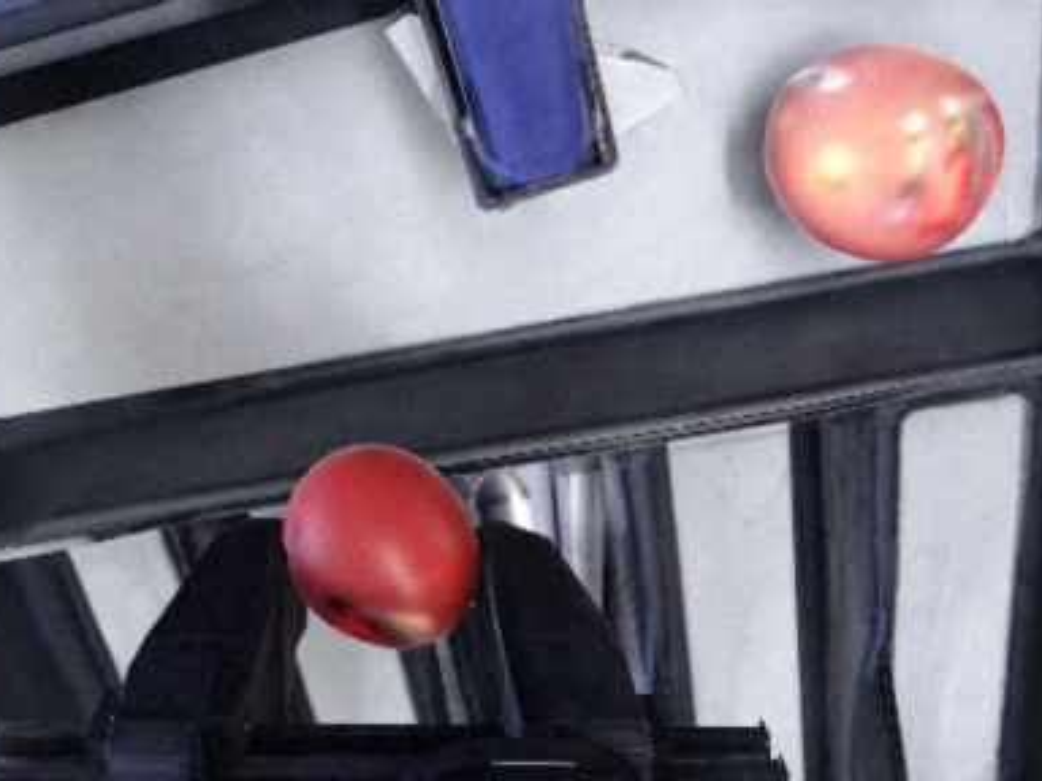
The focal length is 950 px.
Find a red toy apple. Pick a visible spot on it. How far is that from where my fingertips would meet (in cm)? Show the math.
Where the fingertips would meet: at (385, 575), depth ~ 16.1 cm
Red toy apple: at (354, 573), depth ~ 13.9 cm
Ahead = object depth - fingertip depth = 13.9 - 16.1 = -2.2 cm
Right of the fingertips ~ -0.4 cm
Down from the fingertips ~ -0.5 cm
Total distance = sqrt(ahead**2 + right**2 + down**2) = sqrt((-2.2)**2 + (-0.4)**2 + (-0.5)**2) = 2.3 cm
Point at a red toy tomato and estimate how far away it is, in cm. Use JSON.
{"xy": [866, 183], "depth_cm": 18.2}
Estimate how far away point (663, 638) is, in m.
0.280
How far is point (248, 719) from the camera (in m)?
0.118
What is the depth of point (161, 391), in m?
0.247
